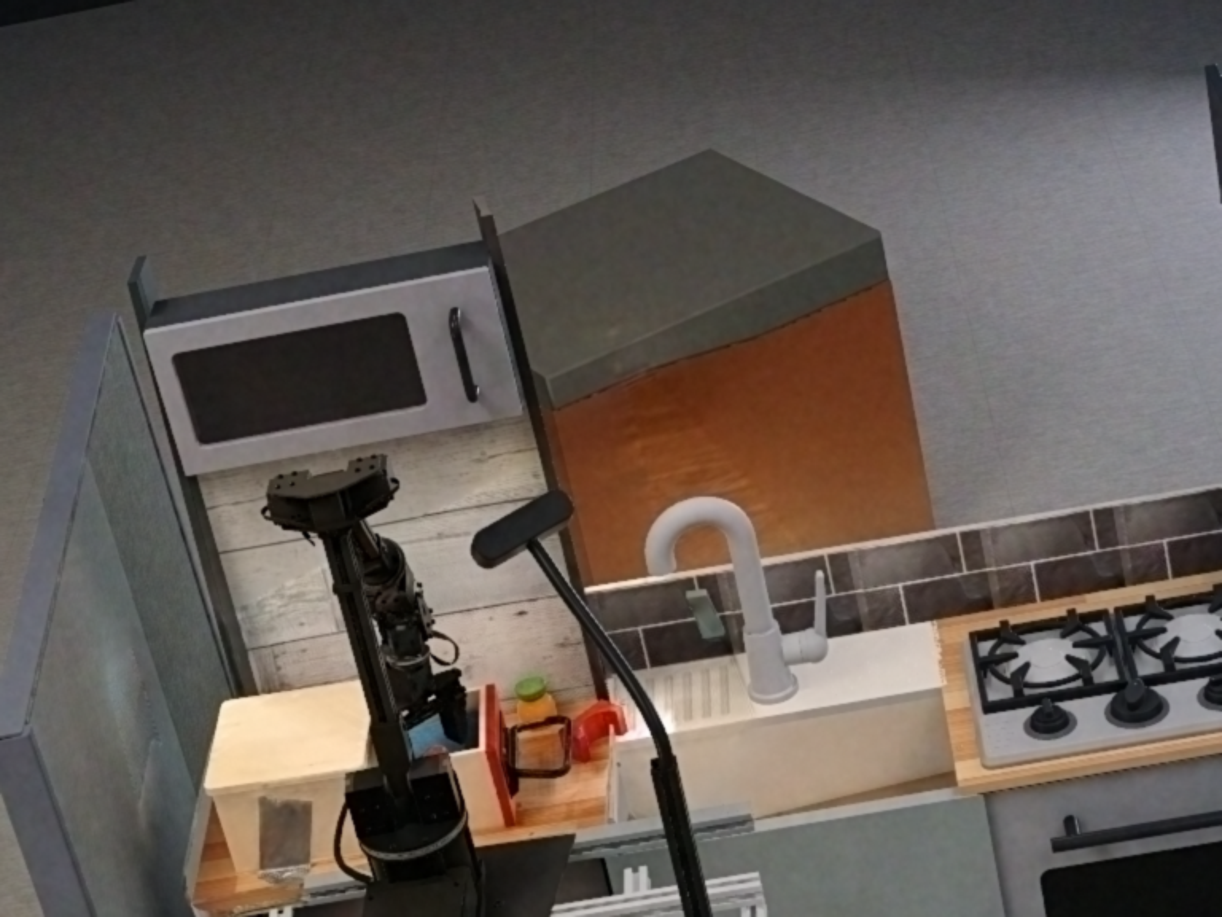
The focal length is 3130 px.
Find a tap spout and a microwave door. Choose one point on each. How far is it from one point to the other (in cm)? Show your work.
Tap spout: pixel (700, 510), depth ≈ 288.2 cm
Microwave door: pixel (228, 411), depth ≈ 285.4 cm
Gap across the image ≈ 44.2 cm
Depth gap = 288.2 - 285.4 = 2.8 cm
Total distance = √(gap across the image² + depth gap²) = √(44.2² + 2.8²) = 44.3 cm
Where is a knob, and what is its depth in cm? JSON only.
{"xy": [1133, 704], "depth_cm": 279.3}
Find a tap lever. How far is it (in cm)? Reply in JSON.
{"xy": [820, 645], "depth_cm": 295.4}
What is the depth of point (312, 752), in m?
2.871
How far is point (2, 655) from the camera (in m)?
4.492
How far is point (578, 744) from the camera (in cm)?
293.9
